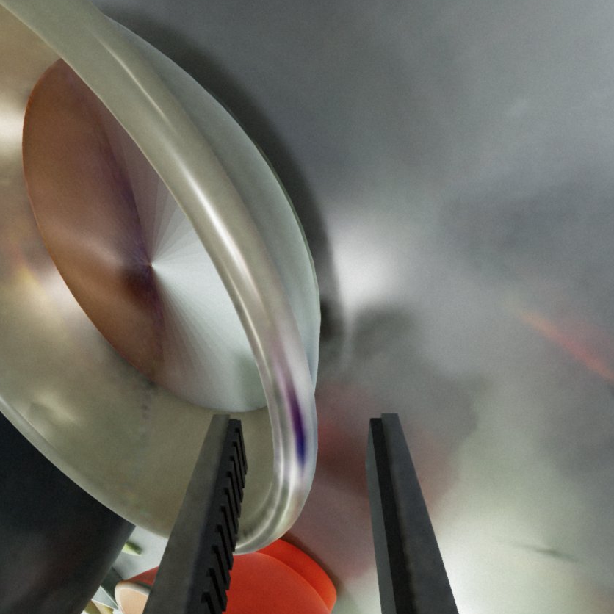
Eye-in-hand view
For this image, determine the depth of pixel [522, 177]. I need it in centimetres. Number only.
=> 13.0
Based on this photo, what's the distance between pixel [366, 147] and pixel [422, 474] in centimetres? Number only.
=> 16.1
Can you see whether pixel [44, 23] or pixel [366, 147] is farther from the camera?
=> pixel [366, 147]
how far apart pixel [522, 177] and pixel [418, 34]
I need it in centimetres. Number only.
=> 5.3
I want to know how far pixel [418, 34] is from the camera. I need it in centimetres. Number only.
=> 12.6
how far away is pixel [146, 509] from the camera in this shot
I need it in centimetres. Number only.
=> 20.9
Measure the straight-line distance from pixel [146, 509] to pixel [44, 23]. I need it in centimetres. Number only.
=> 19.9
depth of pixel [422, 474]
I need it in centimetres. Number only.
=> 21.7
